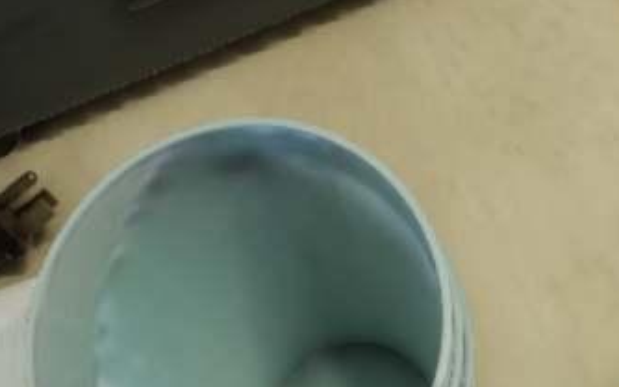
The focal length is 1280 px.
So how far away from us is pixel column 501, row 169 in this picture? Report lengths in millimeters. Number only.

424

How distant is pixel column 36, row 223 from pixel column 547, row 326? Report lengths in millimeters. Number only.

173

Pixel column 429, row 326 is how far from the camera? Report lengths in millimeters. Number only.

326

